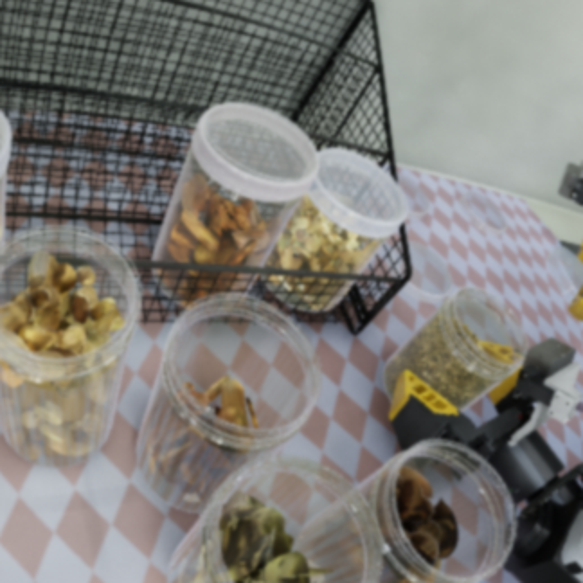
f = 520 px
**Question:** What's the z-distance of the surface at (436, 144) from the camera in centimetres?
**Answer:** Its depth is about 72.4 cm.

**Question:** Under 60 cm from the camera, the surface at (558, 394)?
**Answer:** yes

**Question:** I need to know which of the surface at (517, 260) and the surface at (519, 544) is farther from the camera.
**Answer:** Farther: the surface at (517, 260)

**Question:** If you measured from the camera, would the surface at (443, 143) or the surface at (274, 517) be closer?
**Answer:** The nearer one is the surface at (274, 517).

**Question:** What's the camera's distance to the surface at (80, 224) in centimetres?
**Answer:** About 43.8 cm from the camera.

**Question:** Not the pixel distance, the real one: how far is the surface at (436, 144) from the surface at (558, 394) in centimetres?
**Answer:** My estimate is 49.7 cm.

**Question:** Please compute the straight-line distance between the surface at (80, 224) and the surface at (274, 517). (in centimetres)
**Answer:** roughly 30.1 cm

